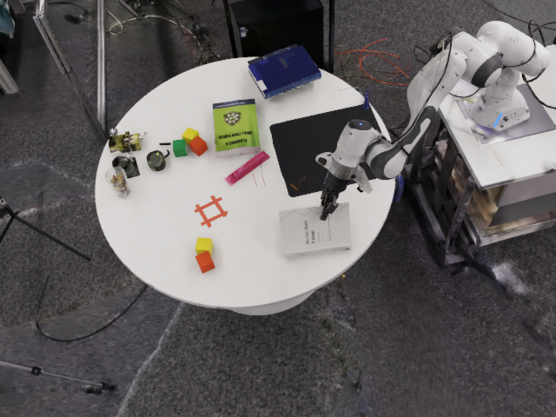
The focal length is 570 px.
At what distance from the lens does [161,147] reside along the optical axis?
2335mm

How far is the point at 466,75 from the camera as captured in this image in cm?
171.7

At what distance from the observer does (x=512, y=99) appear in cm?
212.5

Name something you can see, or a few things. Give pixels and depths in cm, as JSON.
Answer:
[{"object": "white book", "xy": [297, 242], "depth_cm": 197.3}, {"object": "green book", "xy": [236, 119], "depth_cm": 232.6}, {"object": "small olive green vice", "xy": [116, 146], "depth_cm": 229.9}, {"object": "clear glass", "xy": [124, 189], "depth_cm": 217.0}, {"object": "red cube", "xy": [199, 149], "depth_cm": 226.6}]

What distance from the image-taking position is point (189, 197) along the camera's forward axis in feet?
7.201

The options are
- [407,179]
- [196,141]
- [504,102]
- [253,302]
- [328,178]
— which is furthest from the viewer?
[407,179]

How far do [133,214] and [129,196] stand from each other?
0.084m

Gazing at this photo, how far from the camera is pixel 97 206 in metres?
2.203

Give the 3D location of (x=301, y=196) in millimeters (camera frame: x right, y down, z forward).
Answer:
(87, -45, 2162)

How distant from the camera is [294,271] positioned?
2.000 metres

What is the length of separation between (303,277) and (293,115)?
743mm

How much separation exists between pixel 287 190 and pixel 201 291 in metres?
0.506

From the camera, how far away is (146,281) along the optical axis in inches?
79.48

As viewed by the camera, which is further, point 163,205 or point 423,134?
point 163,205

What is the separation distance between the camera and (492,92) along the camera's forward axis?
2.085 m

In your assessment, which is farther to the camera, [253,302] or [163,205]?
[163,205]

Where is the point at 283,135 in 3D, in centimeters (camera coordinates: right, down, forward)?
(2.3, -29.6, 231.9)

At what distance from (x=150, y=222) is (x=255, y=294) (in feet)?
1.661
